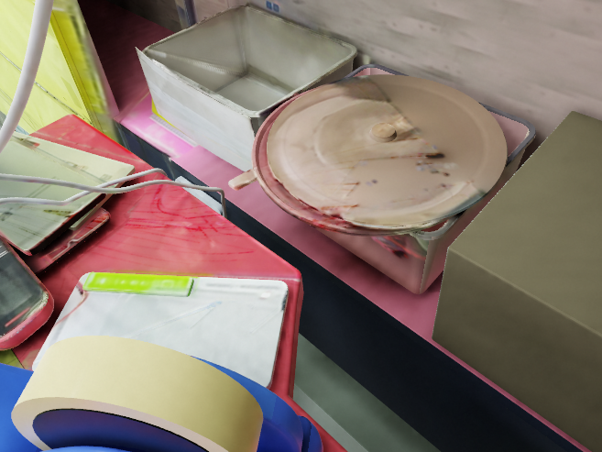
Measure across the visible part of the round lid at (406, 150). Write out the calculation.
Real span ~ 22.0 cm
Edges: (266, 150), (507, 150)
Apparent span = 507 - 266 = 241 px
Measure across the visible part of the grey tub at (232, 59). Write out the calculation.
Real span ~ 21.0 cm
Edges: (174, 127), (284, 20)
Apparent span = sqrt((284 - 174)**2 + (127 - 20)**2) = 153 px
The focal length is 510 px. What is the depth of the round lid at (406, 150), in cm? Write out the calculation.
Distance from the camera = focal length * real span / apparent span = 510 * 22.0 / 241 = 46.6 cm
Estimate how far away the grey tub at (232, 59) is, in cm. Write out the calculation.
Distance from the camera = focal length * real span / apparent span = 510 * 21.0 / 153 = 70.0 cm
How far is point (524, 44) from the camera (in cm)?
47.8
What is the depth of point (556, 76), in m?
0.473
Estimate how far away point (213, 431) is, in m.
0.169
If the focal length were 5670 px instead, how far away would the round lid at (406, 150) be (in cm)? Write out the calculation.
Distance from the camera = focal length * real span / apparent span = 5670 * 22.0 / 241 = 517.6 cm
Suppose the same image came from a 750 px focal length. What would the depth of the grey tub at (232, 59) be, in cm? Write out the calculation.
Distance from the camera = focal length * real span / apparent span = 750 * 21.0 / 153 = 102.9 cm
